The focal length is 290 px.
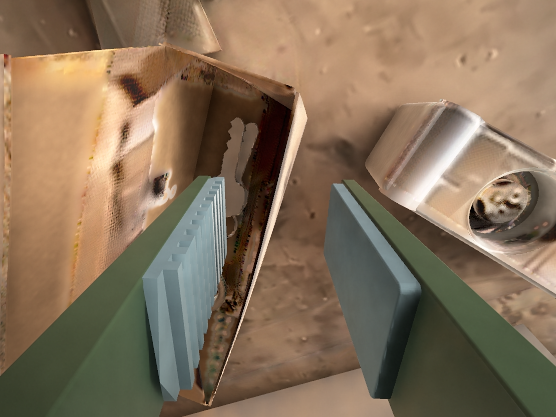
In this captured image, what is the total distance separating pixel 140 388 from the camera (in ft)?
0.119

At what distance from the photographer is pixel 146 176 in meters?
0.111

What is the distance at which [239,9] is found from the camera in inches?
5.23

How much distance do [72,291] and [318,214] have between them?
0.116 m

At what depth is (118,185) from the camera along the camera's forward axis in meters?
0.098

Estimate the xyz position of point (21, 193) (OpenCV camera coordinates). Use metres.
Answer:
(-0.064, -0.004, 0.070)

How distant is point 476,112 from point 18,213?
174mm

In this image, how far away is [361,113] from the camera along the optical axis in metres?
0.141

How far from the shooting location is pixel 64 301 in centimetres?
9.7

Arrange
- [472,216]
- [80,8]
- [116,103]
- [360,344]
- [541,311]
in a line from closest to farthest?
[360,344] < [116,103] < [472,216] < [80,8] < [541,311]

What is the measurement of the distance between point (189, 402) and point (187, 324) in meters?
0.240

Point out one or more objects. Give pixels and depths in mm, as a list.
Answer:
- small keys (241,156): 151 mm
- silver metal block (440,154): 95 mm

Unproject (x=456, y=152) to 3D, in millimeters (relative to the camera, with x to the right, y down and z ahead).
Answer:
(58, -18, 96)

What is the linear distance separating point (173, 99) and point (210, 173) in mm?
54

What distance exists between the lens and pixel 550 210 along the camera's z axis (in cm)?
10.6

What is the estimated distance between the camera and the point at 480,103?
0.436 feet

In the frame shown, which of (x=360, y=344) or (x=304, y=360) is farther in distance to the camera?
(x=304, y=360)
